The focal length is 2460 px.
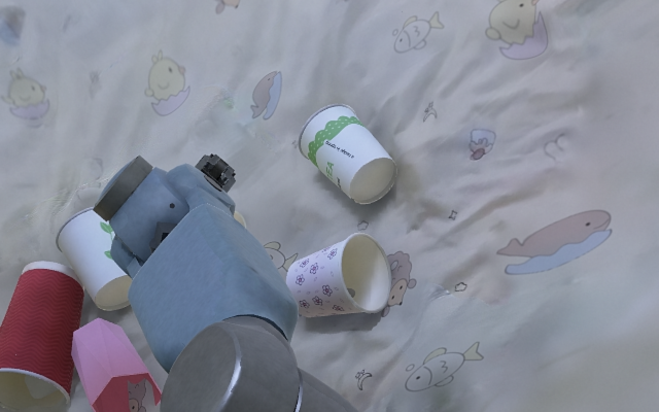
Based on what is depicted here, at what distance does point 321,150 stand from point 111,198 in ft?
1.245

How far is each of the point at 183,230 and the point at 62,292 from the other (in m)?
0.552

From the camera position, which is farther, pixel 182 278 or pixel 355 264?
pixel 355 264

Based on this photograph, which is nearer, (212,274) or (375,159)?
(212,274)

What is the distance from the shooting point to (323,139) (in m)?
2.263

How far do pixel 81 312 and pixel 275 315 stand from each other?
0.686 metres

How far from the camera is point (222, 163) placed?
2179mm

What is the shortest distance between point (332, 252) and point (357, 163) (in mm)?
99

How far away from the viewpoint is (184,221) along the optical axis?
1848 millimetres

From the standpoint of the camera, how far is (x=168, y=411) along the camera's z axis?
1.624 meters

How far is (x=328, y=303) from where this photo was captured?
2184 millimetres

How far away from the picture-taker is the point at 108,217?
193.5 centimetres

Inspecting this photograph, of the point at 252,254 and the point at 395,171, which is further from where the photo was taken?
the point at 395,171

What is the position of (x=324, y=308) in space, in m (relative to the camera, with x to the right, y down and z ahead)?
(-0.004, 0.091, 2.193)

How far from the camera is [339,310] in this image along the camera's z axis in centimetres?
218.9

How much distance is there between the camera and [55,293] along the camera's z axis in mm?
2363

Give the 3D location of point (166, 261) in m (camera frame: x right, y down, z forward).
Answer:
(-0.121, 0.041, 1.830)

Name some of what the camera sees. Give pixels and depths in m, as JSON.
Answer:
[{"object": "white paper cup", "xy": [318, 138], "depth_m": 2.267}, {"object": "pink faceted plastic cup", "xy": [92, 343], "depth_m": 2.301}, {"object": "pale pink patterned paper cup", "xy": [367, 271], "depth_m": 2.227}]
